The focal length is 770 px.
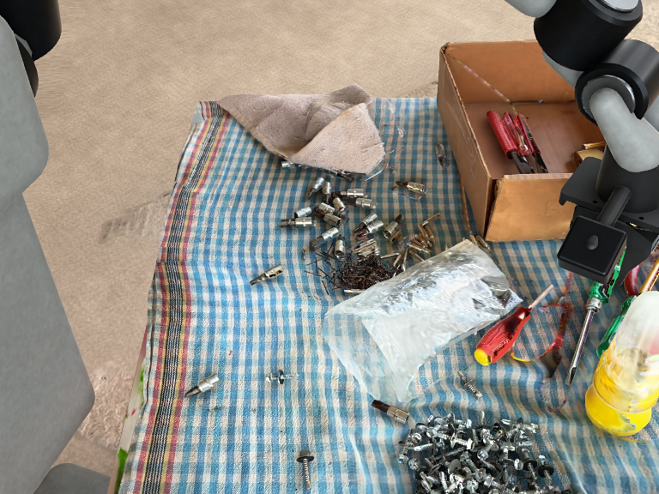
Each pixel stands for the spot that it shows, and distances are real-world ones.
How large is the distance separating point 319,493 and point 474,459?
0.129 metres

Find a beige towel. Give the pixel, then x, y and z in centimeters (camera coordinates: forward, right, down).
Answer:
[314,129], at (92.0, -1.8, -14.1)

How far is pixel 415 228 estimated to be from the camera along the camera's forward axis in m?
0.832

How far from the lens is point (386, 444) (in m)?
0.636

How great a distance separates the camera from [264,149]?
3.088 ft

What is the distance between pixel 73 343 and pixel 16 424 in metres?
0.084

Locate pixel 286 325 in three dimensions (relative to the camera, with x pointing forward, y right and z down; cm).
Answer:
(73.1, -4.1, 7.4)

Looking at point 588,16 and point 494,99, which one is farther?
point 494,99

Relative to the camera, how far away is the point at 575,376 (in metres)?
0.685

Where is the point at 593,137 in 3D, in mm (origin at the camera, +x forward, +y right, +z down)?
(944, 323, -134)

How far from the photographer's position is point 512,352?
0.706 meters

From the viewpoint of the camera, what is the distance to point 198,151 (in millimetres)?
936

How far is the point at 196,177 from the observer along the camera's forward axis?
90.3 centimetres

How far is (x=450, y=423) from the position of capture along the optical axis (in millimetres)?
644

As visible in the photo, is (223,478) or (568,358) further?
(568,358)

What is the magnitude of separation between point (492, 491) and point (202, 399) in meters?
0.257

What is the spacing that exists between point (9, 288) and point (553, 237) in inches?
20.99

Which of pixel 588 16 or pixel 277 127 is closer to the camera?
pixel 588 16

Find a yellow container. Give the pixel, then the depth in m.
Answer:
(611, 420), 0.630 m
